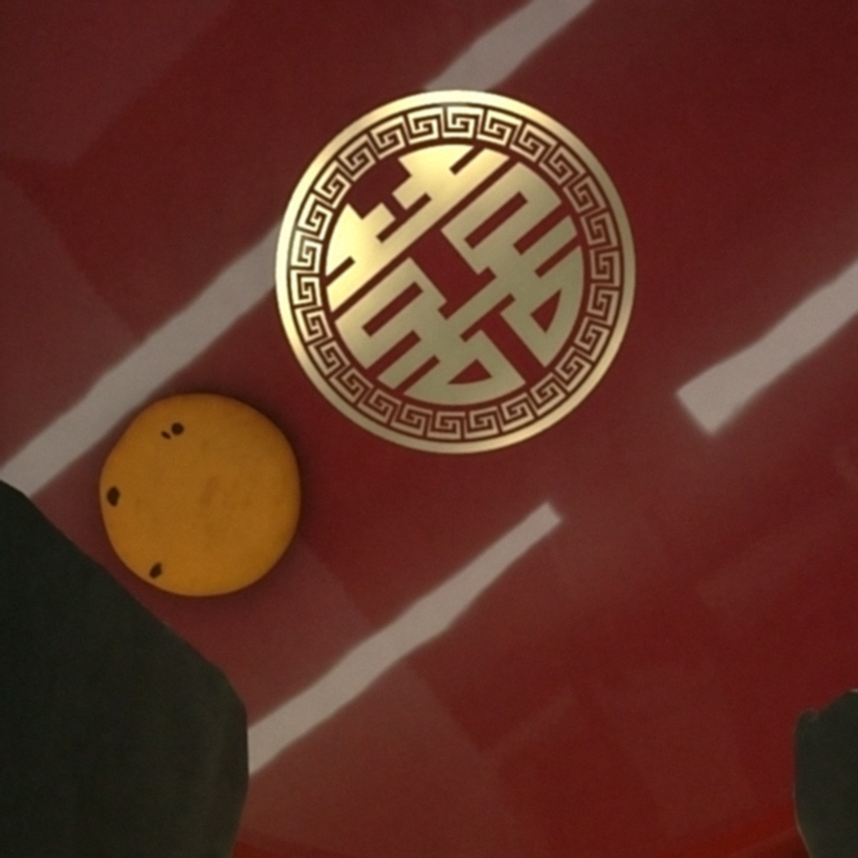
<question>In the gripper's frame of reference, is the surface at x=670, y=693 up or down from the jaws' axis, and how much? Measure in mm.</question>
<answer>Down by 65 millimeters</answer>
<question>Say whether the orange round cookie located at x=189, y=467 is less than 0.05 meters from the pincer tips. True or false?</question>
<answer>False</answer>
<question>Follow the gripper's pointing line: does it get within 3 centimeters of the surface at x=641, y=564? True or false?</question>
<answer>False</answer>
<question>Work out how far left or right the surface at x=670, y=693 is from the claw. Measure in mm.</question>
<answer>Right by 43 millimeters</answer>
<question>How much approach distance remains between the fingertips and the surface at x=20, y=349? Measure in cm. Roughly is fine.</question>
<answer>12 centimeters</answer>
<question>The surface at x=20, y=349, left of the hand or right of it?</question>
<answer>Left</answer>
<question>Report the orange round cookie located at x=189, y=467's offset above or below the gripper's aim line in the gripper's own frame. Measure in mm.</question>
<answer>Down by 14 millimeters</answer>
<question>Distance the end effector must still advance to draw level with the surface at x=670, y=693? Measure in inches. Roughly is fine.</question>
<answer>4 inches</answer>
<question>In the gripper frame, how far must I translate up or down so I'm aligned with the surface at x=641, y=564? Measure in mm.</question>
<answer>Down by 37 millimeters</answer>
